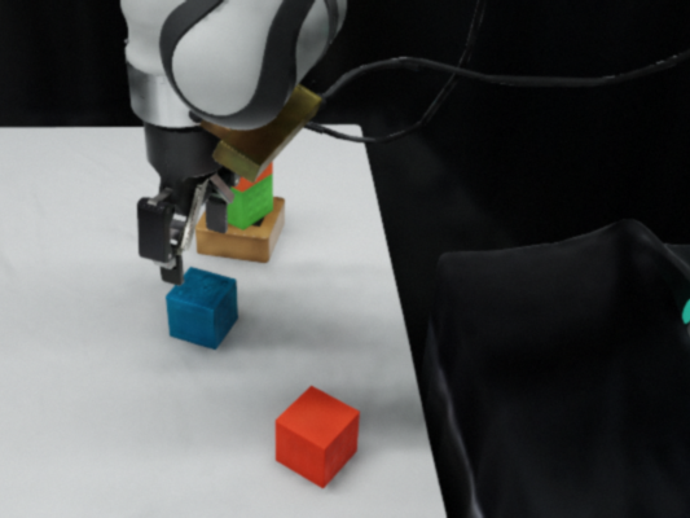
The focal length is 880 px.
The red cube located at (317, 437) or the wooden block located at (244, 242), farther from camera? Return JSON.
=> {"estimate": "wooden block"}
Roughly how much farther back than the point at (66, 136) is the point at (30, 100) (cm)? Return JSON.
=> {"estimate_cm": 19.9}
What's the distance to the blue cube located at (201, 298) from the camera position (cm)? Return JSON.
=> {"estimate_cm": 88.9}
At what distance from the camera does the point at (187, 517) appear (cm)? Return JSON.
=> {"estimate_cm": 74.9}
